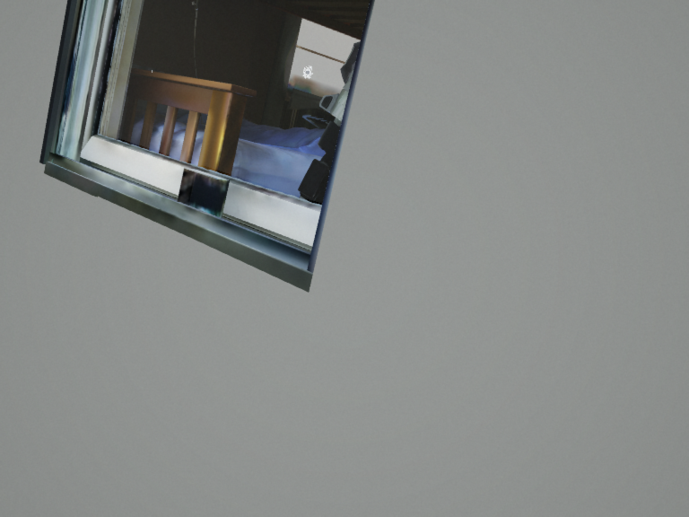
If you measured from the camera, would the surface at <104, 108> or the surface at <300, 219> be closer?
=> surface at <300, 219>
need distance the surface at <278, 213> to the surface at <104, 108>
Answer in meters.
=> 0.67
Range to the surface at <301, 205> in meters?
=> 1.13
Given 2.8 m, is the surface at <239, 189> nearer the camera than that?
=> yes
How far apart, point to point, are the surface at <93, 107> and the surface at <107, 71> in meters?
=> 0.08
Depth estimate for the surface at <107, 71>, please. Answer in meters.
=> 1.61
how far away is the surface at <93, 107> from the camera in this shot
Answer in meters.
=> 1.63
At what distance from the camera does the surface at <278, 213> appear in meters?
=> 1.17
